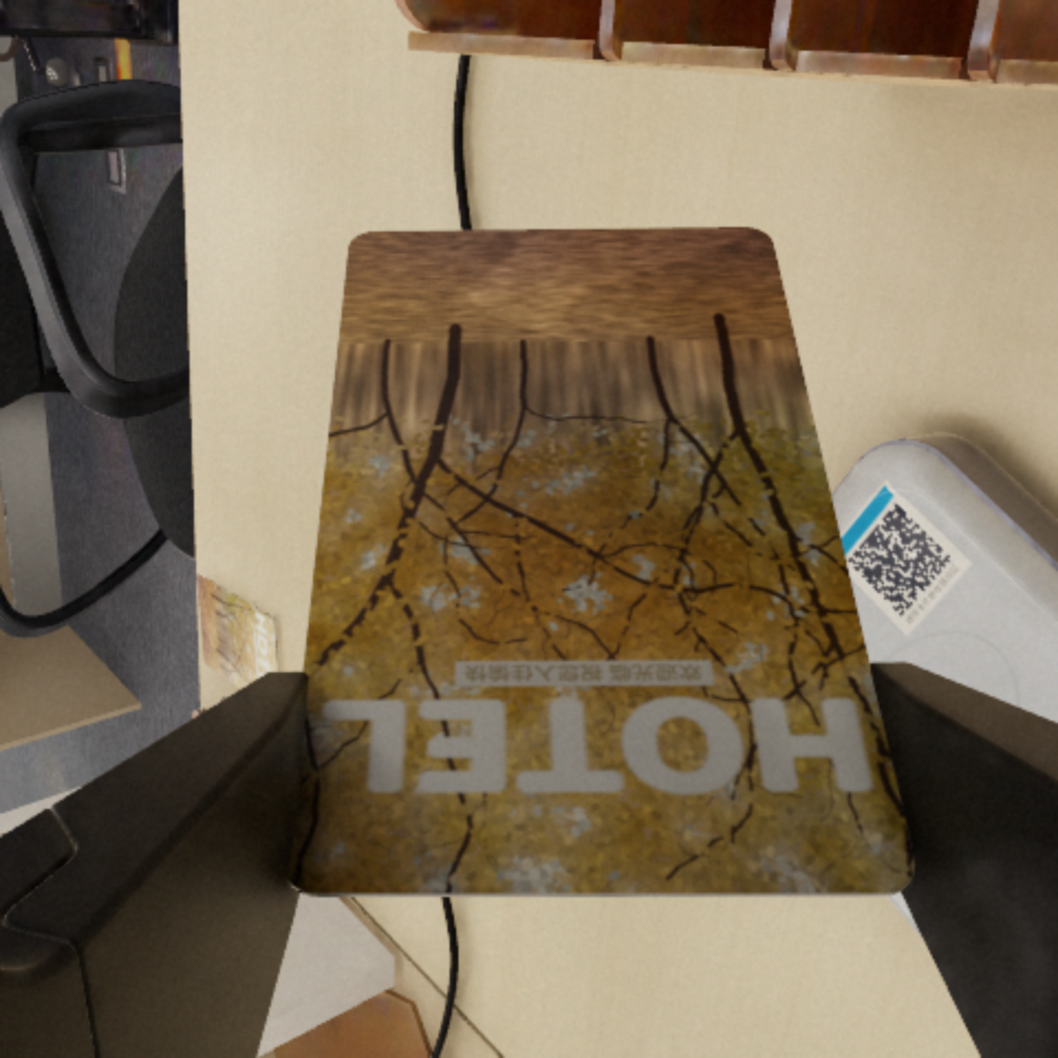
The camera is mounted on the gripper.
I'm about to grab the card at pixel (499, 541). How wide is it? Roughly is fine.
around 0.05 m
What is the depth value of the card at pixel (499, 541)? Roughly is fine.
around 0.12 m
